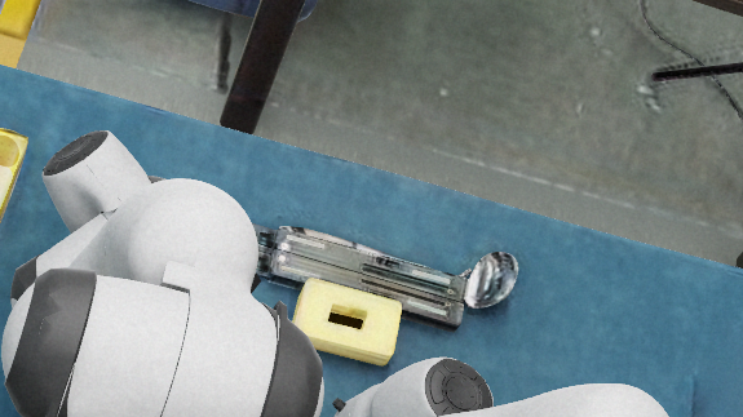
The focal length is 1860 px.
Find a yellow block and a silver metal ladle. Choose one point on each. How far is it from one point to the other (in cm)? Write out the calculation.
Yellow block: at (362, 335), depth ≈ 201.0 cm
Silver metal ladle: at (492, 276), depth ≈ 211.9 cm
Difference in the image plane ≈ 15.8 cm
Depth difference = 211.9 - 201.0 = 10.9 cm
Total distance = sqrt(difference in the image plane^2 + depth difference^2) = sqrt(15.8^2 + 10.9^2) = 19.2 cm
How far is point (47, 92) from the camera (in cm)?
208.0
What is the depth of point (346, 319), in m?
2.031
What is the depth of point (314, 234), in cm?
207.6
